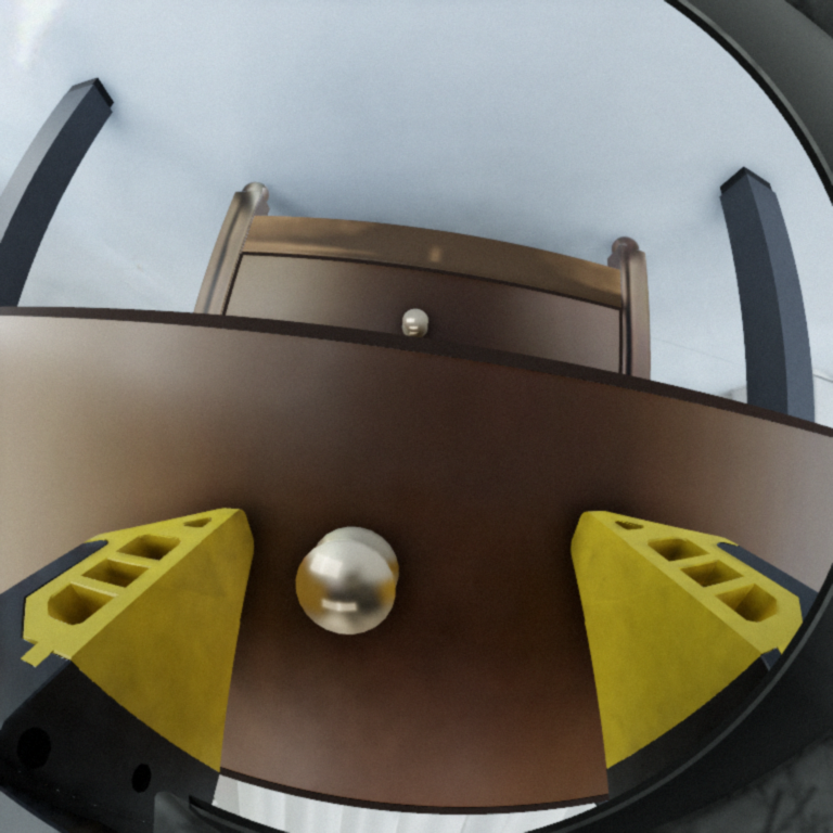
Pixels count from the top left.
Between the spot at <25, 459> and the spot at <102, 116>, the end effector is closest to the spot at <25, 459>.
Horizontally, the spot at <338, 320> is offset from the gripper to the left.
The along-axis distance from the fingertips to the spot at <338, 320> works out to 29 centimeters.
